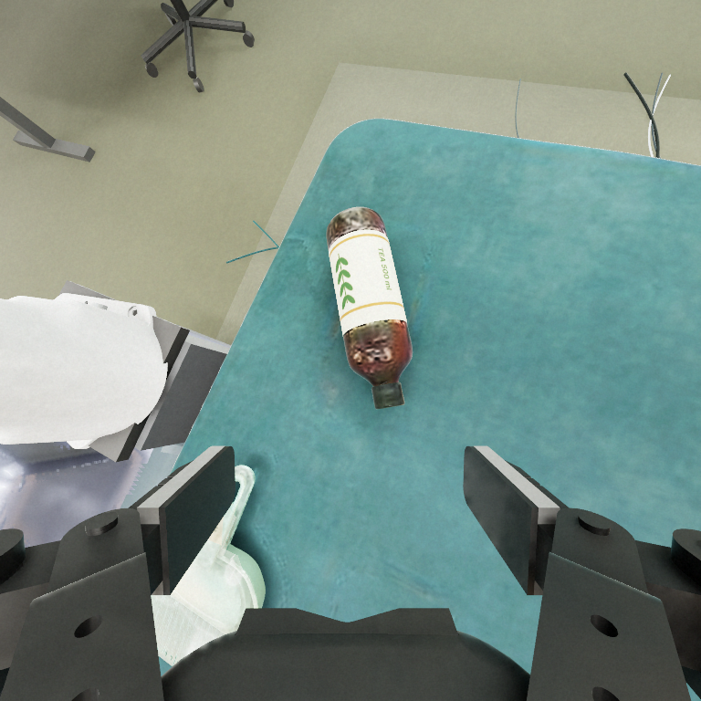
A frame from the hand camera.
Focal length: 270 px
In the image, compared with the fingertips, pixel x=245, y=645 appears lower.
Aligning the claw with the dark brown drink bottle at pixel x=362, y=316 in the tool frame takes 1.1 centimetres to the right and 6.4 centimetres up.
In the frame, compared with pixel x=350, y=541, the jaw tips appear higher.
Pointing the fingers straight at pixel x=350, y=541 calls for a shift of 0.1 centimetres to the right and 15.7 centimetres down.
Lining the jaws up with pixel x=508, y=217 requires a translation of 17.7 centimetres to the right and 17.6 centimetres up.
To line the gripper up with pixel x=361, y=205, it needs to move 1.5 centimetres to the right.
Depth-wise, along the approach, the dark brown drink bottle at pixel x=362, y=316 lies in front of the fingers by 14.1 centimetres.
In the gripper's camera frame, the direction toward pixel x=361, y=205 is up.
